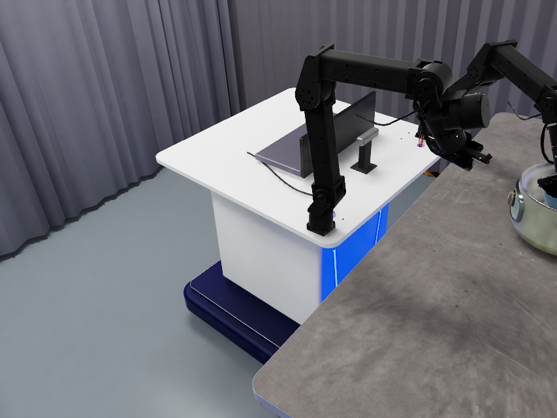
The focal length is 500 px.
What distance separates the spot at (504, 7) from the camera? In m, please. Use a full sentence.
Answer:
From the viewpoint of this photo, the spot at (504, 7) is 2.24 m away.
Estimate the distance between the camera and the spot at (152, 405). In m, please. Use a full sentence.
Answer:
From the lens, the spot at (152, 405) is about 1.77 m away.
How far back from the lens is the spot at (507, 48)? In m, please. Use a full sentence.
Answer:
The spot at (507, 48) appears at a camera distance of 1.25 m.
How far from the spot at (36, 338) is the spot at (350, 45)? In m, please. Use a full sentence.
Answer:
The spot at (350, 45) and the spot at (36, 338) sit about 2.12 m from each other.
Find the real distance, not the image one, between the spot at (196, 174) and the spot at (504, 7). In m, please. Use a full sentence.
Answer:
The Euclidean distance from the spot at (196, 174) to the spot at (504, 7) measures 1.65 m.
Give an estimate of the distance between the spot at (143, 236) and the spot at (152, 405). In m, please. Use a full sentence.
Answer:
distance from the spot at (143, 236) to the spot at (152, 405) is roughly 1.02 m
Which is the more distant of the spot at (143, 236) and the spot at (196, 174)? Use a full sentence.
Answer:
Comparing the spot at (196, 174) and the spot at (143, 236), the more distant object is the spot at (143, 236).
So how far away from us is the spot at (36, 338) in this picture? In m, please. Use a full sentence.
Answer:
The camera sees the spot at (36, 338) at a depth of 2.07 m.
